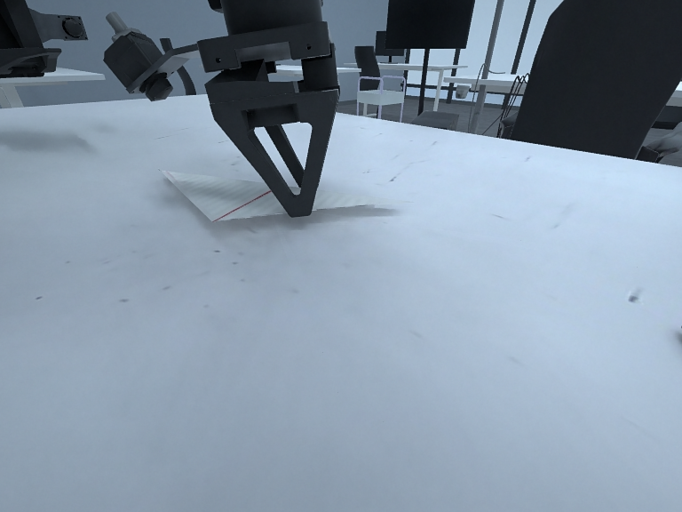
Of the spot at (299, 54) and the white lined paper at (228, 200), nearest the camera position is the spot at (299, 54).
Of the spot at (237, 46) and the spot at (3, 54), the one farther from the camera is the spot at (3, 54).
The scene depth at the spot at (282, 24) is 16.7 centimetres.
Looking through the camera, the spot at (121, 30) is about 18.5 centimetres away.
The image puts the spot at (242, 124) at a depth of 16.9 centimetres.
